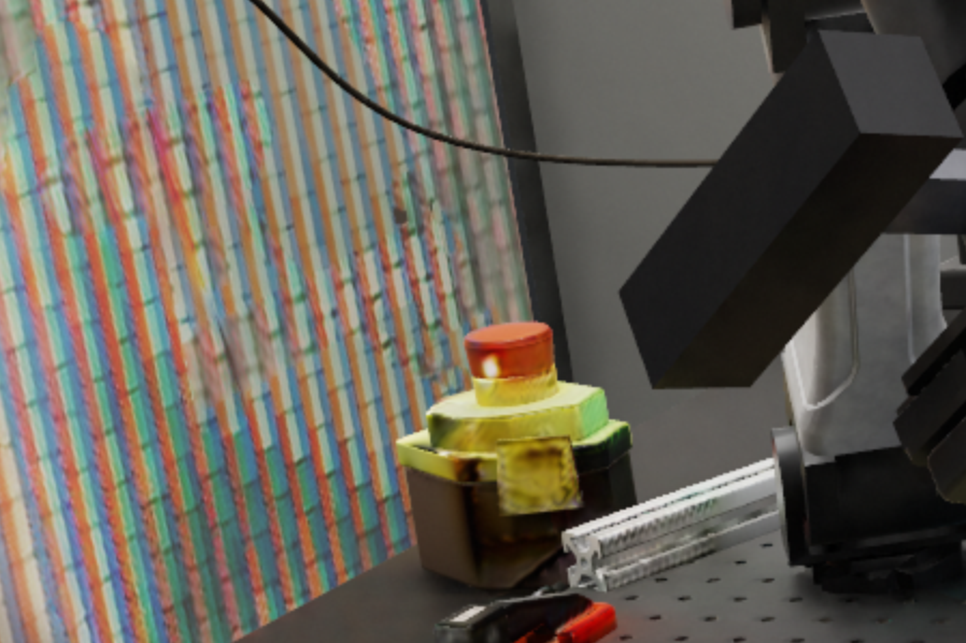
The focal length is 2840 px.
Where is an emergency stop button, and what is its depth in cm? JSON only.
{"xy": [495, 441], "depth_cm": 123.3}
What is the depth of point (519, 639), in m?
1.119
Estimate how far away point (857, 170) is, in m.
0.551
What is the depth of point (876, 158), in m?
0.549
